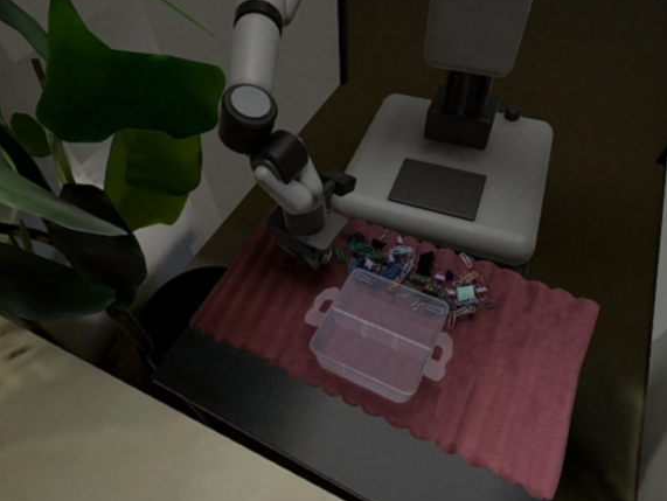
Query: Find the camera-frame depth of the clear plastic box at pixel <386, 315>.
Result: 25.2 inches
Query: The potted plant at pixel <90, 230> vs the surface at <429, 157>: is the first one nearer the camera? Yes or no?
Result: yes
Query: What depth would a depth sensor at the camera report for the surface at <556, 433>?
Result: 21.2 inches
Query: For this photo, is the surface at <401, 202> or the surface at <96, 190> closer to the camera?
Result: the surface at <96, 190>
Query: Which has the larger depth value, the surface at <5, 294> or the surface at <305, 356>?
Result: the surface at <305, 356>
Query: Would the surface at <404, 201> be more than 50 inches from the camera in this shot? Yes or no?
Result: no
